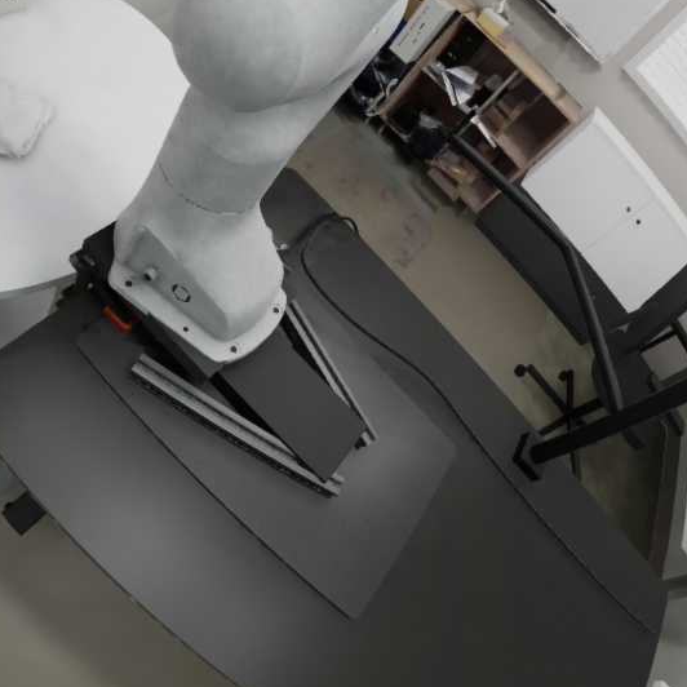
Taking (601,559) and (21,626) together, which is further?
(21,626)

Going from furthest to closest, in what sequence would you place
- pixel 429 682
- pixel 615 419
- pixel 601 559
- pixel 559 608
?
pixel 601 559
pixel 559 608
pixel 615 419
pixel 429 682

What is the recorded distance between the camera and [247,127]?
39.4 cm

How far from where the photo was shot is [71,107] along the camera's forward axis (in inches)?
31.71

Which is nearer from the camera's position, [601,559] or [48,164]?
[48,164]

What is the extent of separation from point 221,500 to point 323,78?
17.24 inches

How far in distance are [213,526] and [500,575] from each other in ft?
1.45

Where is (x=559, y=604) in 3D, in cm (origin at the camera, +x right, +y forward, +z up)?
(36.1, 77.3, -43.8)

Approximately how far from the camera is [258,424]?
60.1 centimetres

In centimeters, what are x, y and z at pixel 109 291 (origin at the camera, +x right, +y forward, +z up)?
(-25.7, 54.7, 5.4)

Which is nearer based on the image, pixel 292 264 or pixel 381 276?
pixel 292 264

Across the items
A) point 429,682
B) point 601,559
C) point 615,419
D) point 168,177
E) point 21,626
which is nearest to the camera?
point 168,177

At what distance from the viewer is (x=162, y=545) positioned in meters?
0.51

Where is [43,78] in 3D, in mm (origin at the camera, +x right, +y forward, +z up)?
(-555, 793, 484)

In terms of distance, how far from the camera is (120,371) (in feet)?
1.81

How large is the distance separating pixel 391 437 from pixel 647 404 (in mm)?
367

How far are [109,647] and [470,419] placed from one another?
103.8 cm

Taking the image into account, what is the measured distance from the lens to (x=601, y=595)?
2.744 feet

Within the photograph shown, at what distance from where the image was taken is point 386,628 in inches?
23.71

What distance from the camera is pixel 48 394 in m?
0.50

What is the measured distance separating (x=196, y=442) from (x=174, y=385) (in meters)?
0.07

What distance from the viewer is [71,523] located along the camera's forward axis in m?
0.46

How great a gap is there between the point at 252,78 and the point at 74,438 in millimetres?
409
